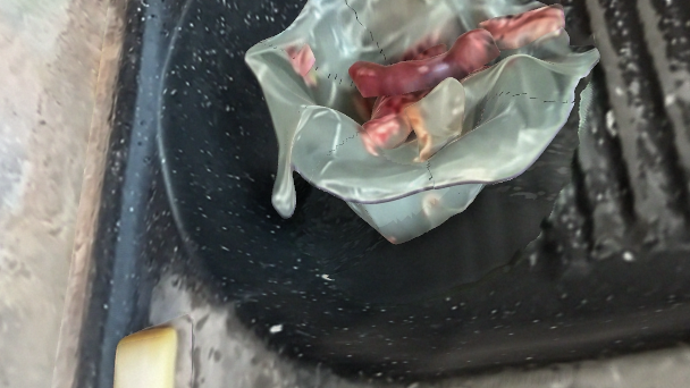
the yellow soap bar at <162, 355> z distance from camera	13.5 inches
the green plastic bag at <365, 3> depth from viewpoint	14.9 inches
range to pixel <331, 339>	12.8 inches
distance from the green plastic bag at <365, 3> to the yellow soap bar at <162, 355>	10.6 inches
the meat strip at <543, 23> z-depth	13.4 inches
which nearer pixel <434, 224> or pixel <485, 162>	Pixel <485, 162>
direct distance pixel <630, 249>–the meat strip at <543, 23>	5.7 inches
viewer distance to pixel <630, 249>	11.3 inches
